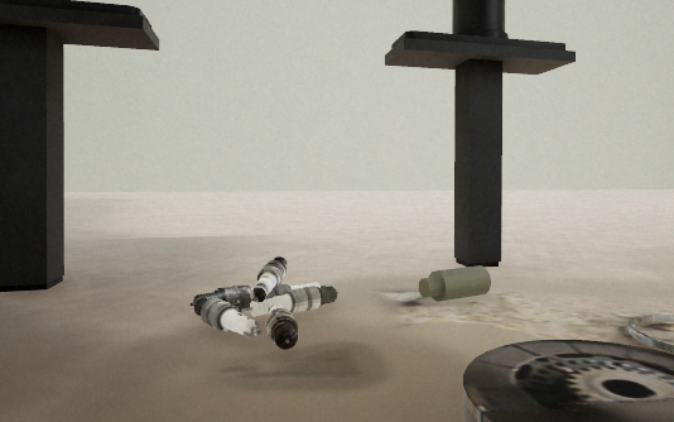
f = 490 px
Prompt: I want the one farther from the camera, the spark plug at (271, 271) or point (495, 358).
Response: the spark plug at (271, 271)

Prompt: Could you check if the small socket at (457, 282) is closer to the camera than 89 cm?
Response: yes

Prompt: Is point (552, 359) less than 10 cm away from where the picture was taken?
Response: no

